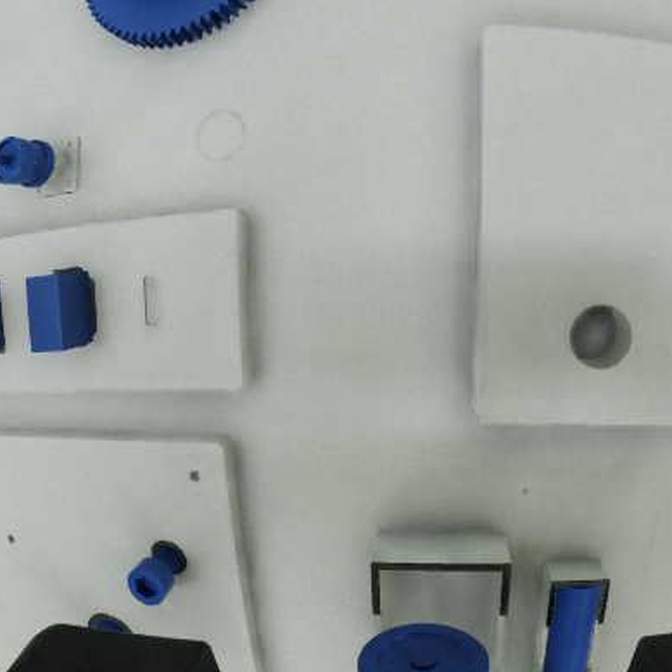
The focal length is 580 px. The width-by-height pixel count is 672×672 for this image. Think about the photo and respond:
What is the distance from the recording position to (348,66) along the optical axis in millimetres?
153

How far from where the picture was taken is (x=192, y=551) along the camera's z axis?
0.563ft

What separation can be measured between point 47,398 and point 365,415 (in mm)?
109

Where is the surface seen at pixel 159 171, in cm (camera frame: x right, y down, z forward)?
(-5.3, -4.9, 16.6)

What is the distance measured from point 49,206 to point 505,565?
17.7 centimetres

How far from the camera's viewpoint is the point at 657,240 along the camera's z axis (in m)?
0.132

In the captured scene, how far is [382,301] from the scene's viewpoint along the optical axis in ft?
0.525

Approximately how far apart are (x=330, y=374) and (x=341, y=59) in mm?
90

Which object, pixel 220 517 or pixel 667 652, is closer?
pixel 667 652

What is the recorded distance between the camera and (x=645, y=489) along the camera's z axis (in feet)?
0.505

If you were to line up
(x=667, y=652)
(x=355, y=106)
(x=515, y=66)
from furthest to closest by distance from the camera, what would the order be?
(x=355, y=106) > (x=515, y=66) > (x=667, y=652)

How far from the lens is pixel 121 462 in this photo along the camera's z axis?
17.1 centimetres

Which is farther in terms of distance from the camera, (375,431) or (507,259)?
(375,431)

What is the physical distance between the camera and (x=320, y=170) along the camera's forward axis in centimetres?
15.8

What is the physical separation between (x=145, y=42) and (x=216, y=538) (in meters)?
0.151

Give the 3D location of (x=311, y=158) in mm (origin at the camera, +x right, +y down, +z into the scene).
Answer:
(-8, -50, 158)

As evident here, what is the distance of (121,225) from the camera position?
6.32 inches
